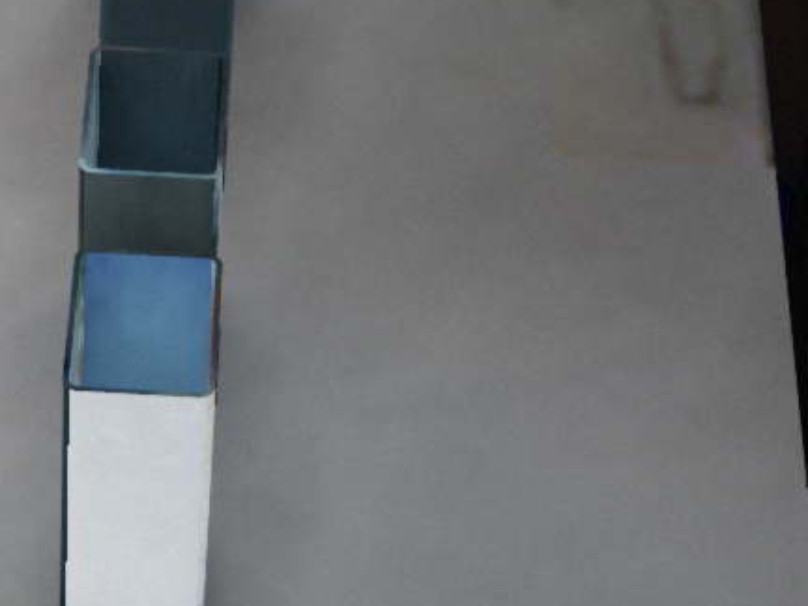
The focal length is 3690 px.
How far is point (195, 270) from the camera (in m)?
0.75
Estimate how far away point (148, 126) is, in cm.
81.0
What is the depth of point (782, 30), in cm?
142.4
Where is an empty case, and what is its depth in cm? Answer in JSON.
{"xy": [135, 161], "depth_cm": 81.7}
